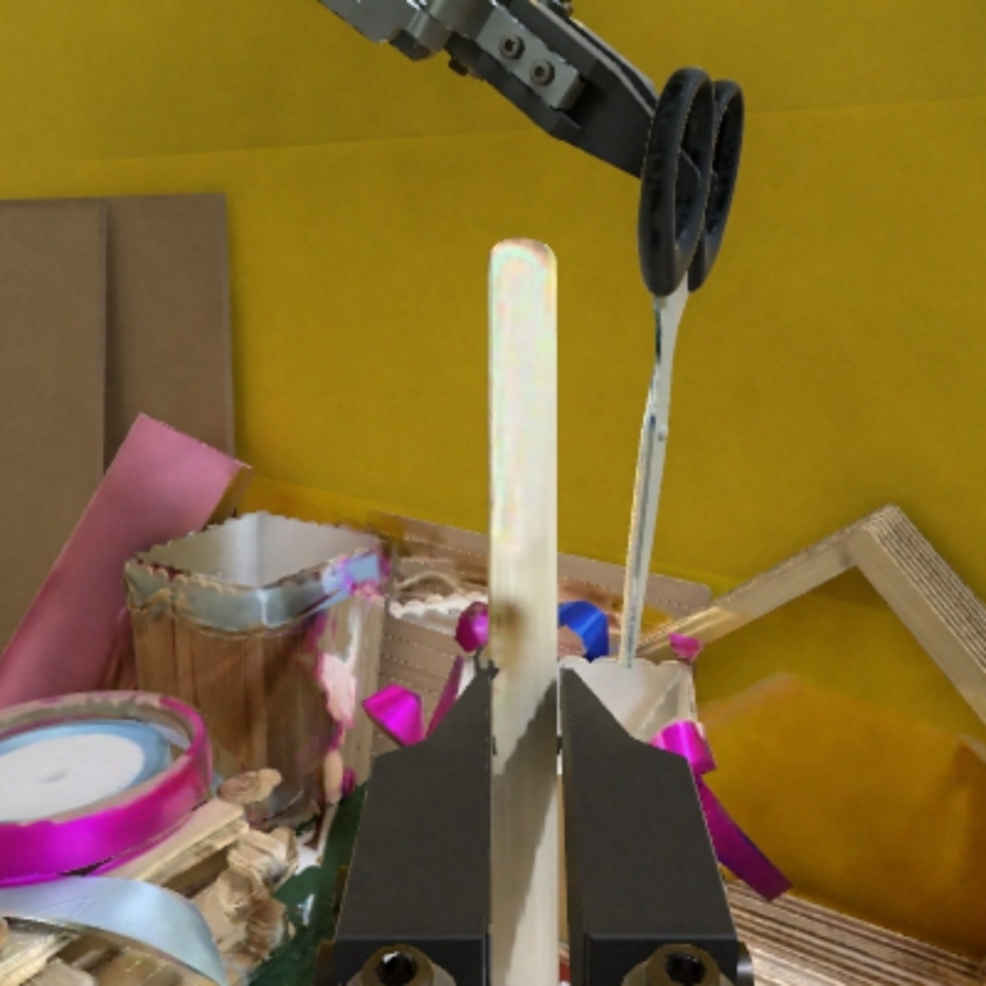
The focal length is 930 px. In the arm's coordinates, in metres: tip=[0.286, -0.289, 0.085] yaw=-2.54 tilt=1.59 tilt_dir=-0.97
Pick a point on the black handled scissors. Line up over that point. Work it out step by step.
Black handled scissors: pixel (669, 223)
Going straight down, the gripper lands: below the picture
Gap right in the picture: about 0.035 m
Gap up in the picture: about 0.095 m
Picture right, in the arm's axes = (cos(yaw), sin(yaw)) = (cos(-2.54), sin(-2.54)) = (-0.824, -0.566)
Picture up, in the arm's axes = (-sin(yaw), cos(yaw)) = (0.566, -0.824)
Move = gap right * picture right + gap up * picture up = 0.035 * (-0.824, -0.566) + 0.095 * (0.566, -0.824) = (0.025, -0.098) m
Goal = tip + move = (0.286, -0.289) + (0.025, -0.098) = (0.311, -0.387) m
Length of the move = sqrt(0.025^2 + (-0.098)^2) = 0.101 m
Lined up before moving (within 0.02 m)? 0.101 >= 0.02, so no
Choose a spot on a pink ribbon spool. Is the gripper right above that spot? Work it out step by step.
Pink ribbon spool: pixel (45, 841)
Going straight down, the gripper lands: below the picture
Gap right in the picture: about -0.145 m
Gap up in the picture: about 0.124 m
Picture right, in the arm's axes = (cos(yaw), sin(yaw)) = (cos(-2.54), sin(-2.54)) = (-0.824, -0.566)
Picture up, in the arm's axes = (-sin(yaw), cos(yaw)) = (0.566, -0.824)
Move = gap right * picture right + gap up * picture up = -0.145 * (-0.824, -0.566) + 0.124 * (0.566, -0.824) = (0.190, -0.020) m
Goal = tip + move = (0.286, -0.289) + (0.190, -0.020) = (0.476, -0.309) m
Length of the move = sqrt(0.190^2 + (-0.020)^2) = 0.191 m
Lined up (within 0.02 m)? 0.191 >= 0.02, so no
